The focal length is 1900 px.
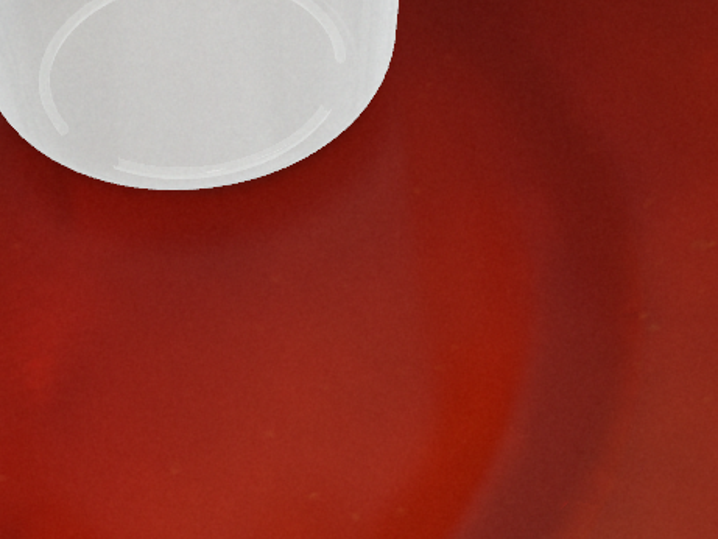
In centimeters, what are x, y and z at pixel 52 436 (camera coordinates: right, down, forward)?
(-4.3, 2.3, 26.3)

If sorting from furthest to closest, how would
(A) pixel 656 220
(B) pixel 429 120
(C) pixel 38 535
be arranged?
(B) pixel 429 120
(A) pixel 656 220
(C) pixel 38 535

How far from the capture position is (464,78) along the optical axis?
30.9 centimetres

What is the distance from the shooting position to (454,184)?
0.294 m

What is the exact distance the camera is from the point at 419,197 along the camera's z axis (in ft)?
0.960

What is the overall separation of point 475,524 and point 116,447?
5.1 centimetres

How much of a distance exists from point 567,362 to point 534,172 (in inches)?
1.50

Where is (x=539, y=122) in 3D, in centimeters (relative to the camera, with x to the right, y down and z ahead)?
(2.8, -2.3, 29.9)

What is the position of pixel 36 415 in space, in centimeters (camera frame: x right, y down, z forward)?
(-4.5, 2.0, 26.6)

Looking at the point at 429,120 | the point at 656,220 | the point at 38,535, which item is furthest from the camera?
the point at 429,120

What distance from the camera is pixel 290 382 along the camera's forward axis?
0.269 m

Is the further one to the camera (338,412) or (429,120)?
(429,120)

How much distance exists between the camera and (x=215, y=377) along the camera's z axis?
270 mm

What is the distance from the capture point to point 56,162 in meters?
0.300

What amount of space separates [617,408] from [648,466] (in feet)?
0.040

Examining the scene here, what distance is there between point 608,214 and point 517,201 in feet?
0.048

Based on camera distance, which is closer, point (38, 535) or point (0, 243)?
point (38, 535)

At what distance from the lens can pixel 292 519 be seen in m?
0.253

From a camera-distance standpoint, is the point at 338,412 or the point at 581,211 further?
the point at 581,211

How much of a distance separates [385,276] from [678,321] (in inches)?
1.73

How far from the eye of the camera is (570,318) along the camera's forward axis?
273 millimetres

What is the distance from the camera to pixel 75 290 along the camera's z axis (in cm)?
28.1

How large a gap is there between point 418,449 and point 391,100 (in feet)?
0.230
